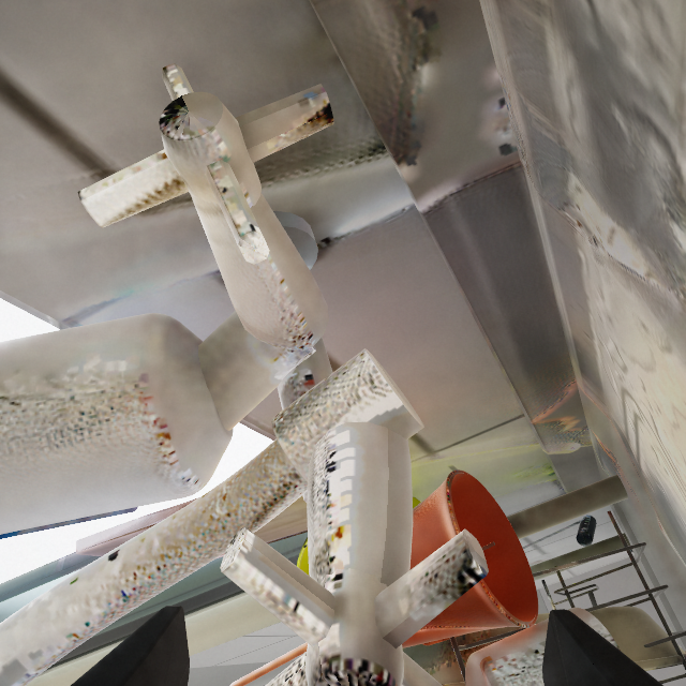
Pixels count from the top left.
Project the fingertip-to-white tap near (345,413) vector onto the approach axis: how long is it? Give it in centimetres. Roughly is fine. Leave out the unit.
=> 6
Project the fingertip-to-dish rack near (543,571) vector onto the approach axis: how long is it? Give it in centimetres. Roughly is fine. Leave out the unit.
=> 24
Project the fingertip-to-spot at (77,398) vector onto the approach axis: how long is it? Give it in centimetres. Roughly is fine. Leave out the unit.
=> 7
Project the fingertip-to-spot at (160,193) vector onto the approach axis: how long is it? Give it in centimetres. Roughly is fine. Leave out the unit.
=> 5
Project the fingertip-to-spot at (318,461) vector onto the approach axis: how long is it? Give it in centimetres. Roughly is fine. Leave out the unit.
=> 5
